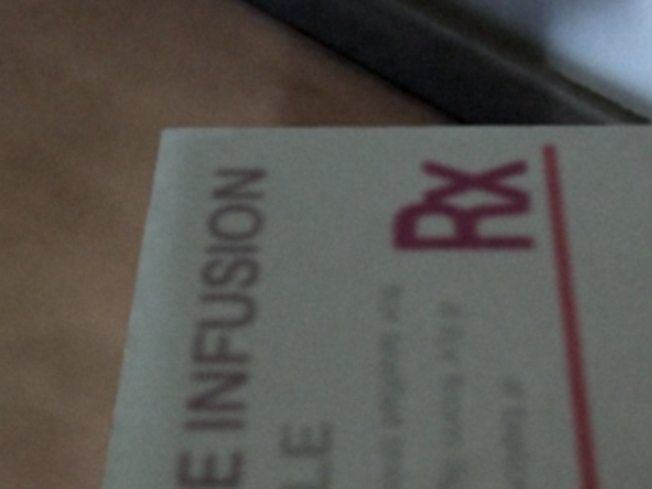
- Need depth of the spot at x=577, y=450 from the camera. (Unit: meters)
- 0.094 m
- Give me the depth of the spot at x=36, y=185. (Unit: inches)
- 11.2 in
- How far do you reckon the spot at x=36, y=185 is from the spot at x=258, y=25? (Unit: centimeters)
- 7.3 cm
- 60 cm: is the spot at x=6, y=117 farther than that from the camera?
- no
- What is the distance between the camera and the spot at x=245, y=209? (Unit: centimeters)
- 11.2 cm
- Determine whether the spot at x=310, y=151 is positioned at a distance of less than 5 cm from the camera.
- no
